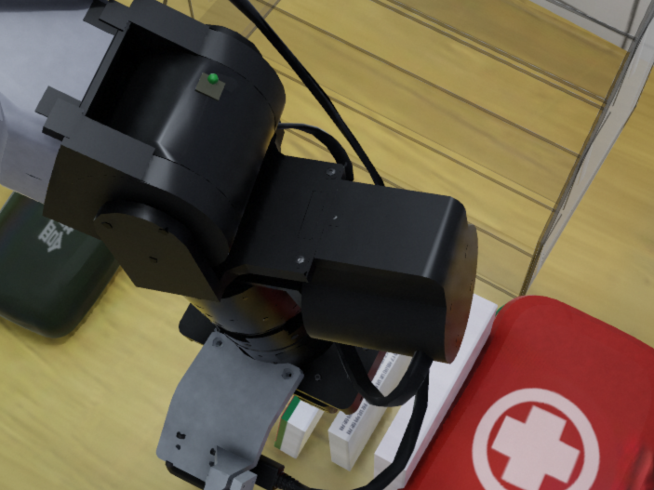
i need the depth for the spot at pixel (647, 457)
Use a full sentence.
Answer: The spot at pixel (647, 457) appears at a camera distance of 587 mm.
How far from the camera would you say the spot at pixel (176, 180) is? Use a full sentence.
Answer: The range from the camera to the spot at pixel (176, 180) is 323 mm.
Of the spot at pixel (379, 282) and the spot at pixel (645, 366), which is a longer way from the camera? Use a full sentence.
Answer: Of the spot at pixel (379, 282) and the spot at pixel (645, 366), the camera is farther from the spot at pixel (645, 366).
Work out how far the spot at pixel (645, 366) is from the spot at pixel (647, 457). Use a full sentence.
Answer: From the spot at pixel (645, 366) to the spot at pixel (647, 457) it is 59 mm.
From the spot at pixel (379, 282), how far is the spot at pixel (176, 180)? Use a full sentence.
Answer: A straight line from the spot at pixel (379, 282) to the spot at pixel (176, 180) would be 87 mm long.
